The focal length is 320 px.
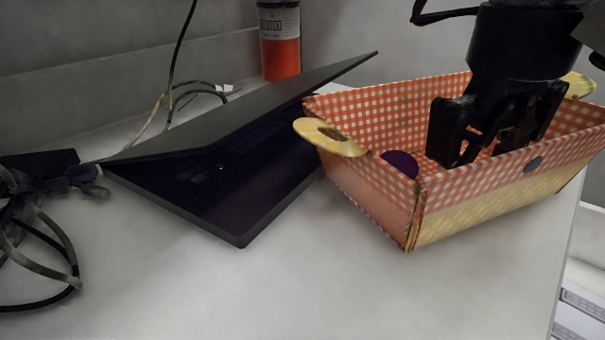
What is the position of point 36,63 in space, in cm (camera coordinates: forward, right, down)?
(44.4, -37.1, -14.8)

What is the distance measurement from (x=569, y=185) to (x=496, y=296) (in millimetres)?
215

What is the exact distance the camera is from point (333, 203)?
352mm

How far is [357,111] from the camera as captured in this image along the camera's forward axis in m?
0.378

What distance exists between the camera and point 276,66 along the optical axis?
0.669m

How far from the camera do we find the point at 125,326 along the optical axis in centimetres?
23.7

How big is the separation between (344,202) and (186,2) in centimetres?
47.6

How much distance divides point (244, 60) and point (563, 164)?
585 mm

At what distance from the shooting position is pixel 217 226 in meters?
0.299

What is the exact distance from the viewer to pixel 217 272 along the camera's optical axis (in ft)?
0.909

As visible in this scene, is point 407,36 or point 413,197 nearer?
point 413,197

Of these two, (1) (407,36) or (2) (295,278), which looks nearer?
(2) (295,278)

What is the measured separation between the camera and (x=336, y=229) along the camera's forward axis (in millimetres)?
318

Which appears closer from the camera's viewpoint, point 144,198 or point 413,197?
point 413,197

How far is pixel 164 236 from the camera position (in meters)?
0.314

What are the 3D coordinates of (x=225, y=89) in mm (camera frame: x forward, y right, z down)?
(544, -132, -138)

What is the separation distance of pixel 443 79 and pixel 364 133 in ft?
0.425
